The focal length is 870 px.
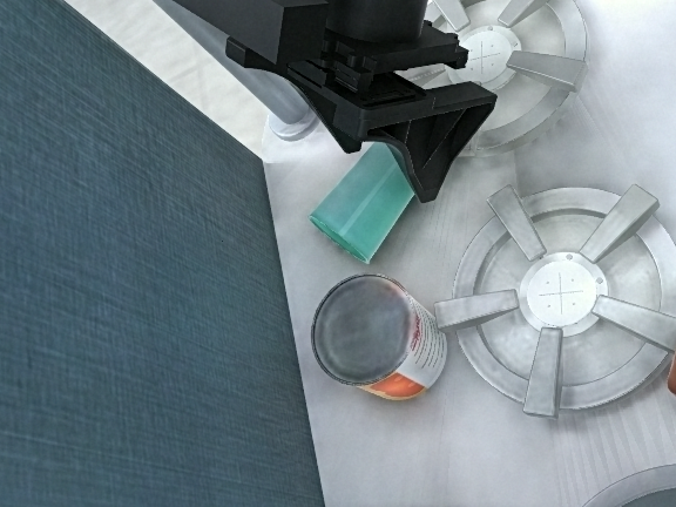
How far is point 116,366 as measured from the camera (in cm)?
38.5

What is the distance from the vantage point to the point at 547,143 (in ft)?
1.74

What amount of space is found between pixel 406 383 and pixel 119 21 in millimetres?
1210

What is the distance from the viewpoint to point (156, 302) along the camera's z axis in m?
0.43

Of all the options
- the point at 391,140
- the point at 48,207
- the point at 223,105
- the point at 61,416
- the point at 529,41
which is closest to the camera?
the point at 61,416

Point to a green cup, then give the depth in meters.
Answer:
[382, 189], 0.527 meters

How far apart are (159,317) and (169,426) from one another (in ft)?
0.18

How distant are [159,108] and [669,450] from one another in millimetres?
335

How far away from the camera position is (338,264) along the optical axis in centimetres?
56.8

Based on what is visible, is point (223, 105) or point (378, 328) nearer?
point (378, 328)

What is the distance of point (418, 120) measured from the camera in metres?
0.47

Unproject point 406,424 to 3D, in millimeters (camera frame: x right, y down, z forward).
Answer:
(40, 100, 511)

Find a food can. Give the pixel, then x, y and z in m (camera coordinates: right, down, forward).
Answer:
(371,336), at (0.018, 0.045, 0.479)

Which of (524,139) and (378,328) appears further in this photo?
(524,139)

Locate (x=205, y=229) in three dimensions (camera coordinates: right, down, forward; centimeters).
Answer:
(-7.7, -1.4, 50.9)

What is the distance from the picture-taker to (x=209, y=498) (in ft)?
1.36

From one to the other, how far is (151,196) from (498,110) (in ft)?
0.74

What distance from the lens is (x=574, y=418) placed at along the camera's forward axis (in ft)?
1.54

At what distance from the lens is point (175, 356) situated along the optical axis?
43.1 centimetres
